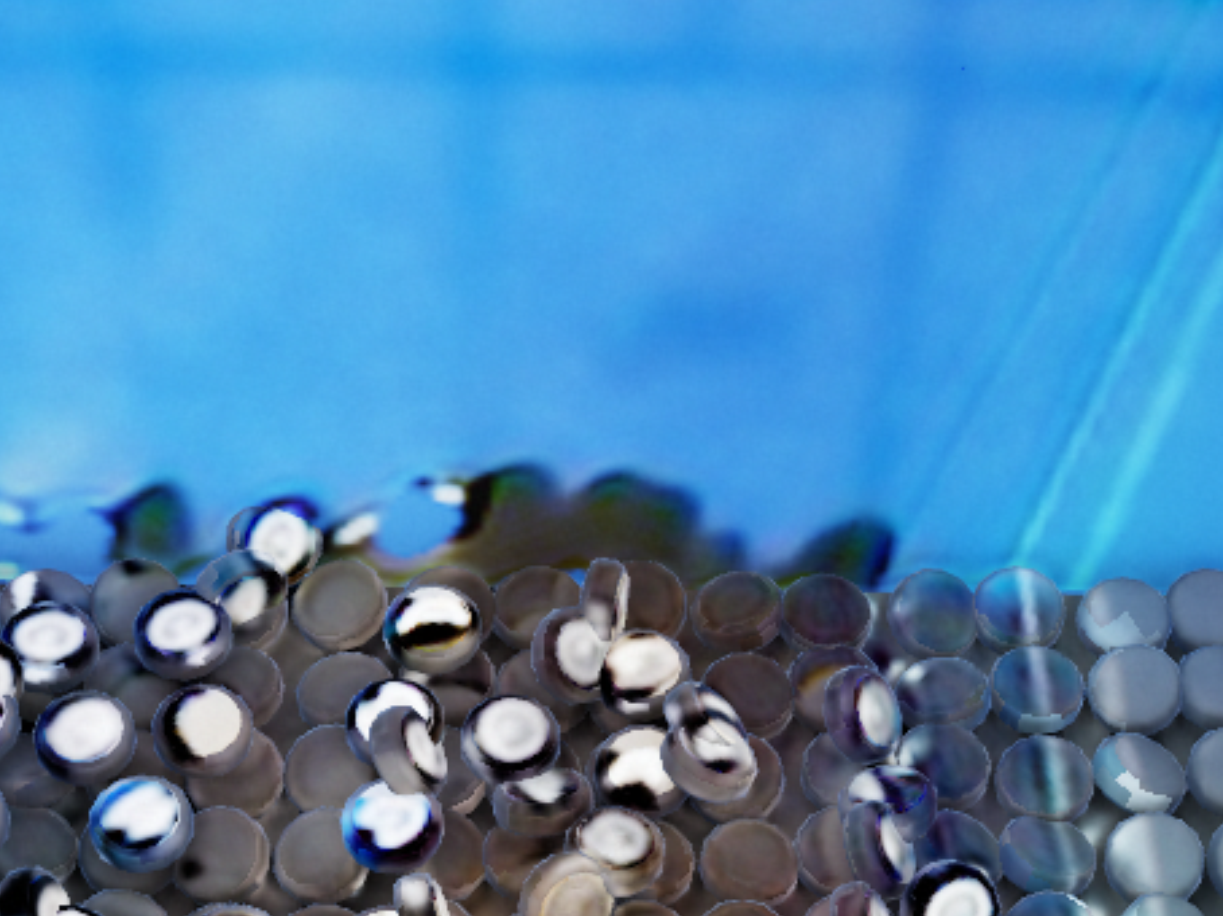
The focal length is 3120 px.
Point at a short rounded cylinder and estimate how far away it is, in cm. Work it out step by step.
Location: (187, 629)
Endpoints: (132, 634), (230, 634)
Apparent size = 230 - 132 = 98 px
Real size ~ 3.3 cm
Depth = focal length * real size / apparent size = 3120 * 3.3 / 98 = 105.1 cm
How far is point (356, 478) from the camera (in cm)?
107.0
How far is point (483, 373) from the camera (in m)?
1.027
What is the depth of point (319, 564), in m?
1.109
